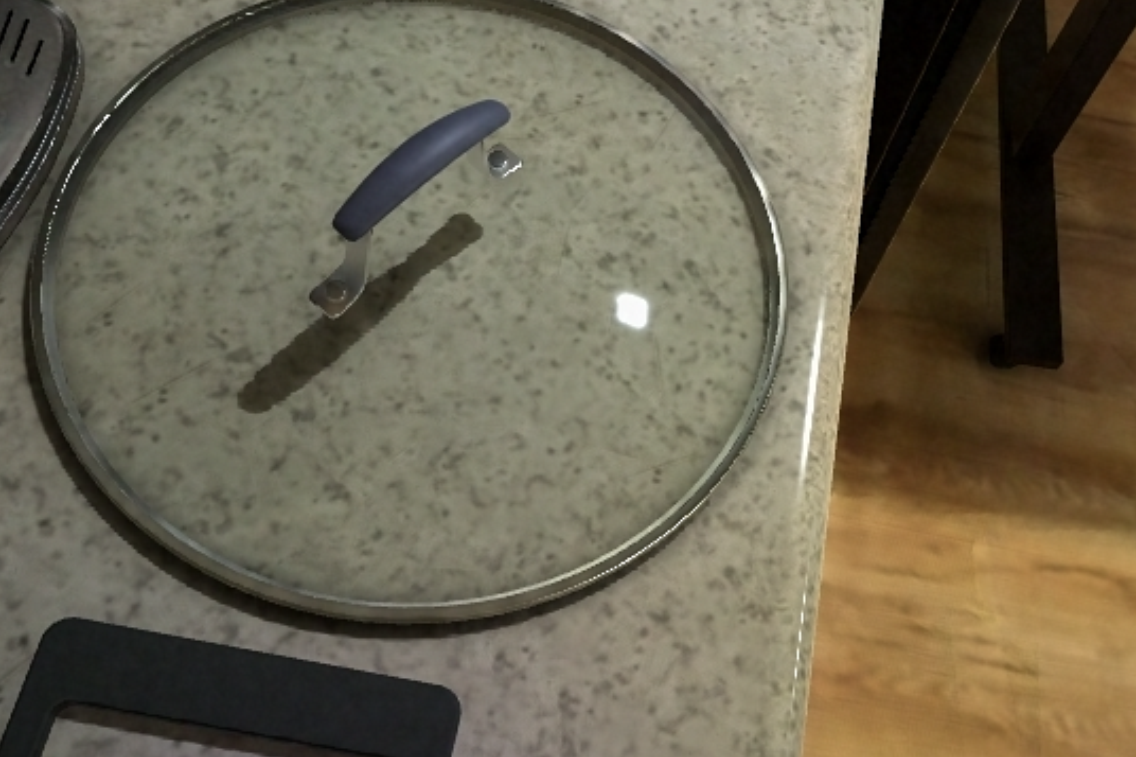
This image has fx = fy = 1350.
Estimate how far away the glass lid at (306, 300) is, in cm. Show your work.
Actual size: about 30.7 cm
Endpoints: (29, 300), (787, 300)
Apparent size = 787 - 29 = 758 px
Distance from the camera = focal length * actual size / apparent size = 1350 * 30.7 / 758 = 54.7 cm
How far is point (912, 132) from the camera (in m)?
0.885
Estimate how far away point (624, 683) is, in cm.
50.9
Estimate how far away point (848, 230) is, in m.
0.626
